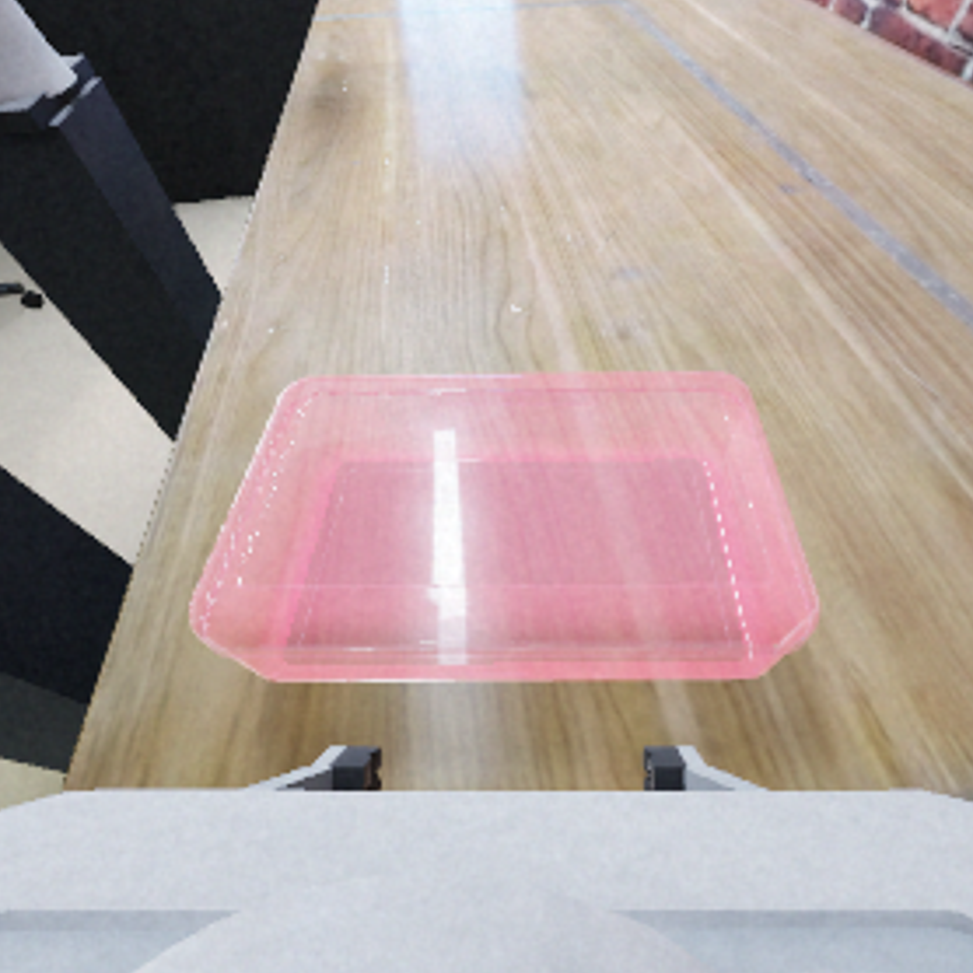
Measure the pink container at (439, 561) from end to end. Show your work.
Real size ~ 19.7 cm
Edge pixels: (221, 530), (794, 523)
Apparent size = sqrt((794 - 221)**2 + (530 - 523)**2) = 573 px
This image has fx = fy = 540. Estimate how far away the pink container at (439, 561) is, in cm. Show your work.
Distance from the camera = focal length * real size / apparent size = 540 * 19.7 / 573 = 18.6 cm
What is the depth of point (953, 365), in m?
0.318
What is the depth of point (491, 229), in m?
0.420
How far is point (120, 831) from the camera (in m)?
0.099
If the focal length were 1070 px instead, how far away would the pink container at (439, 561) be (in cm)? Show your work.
Distance from the camera = focal length * real size / apparent size = 1070 * 19.7 / 573 = 36.8 cm
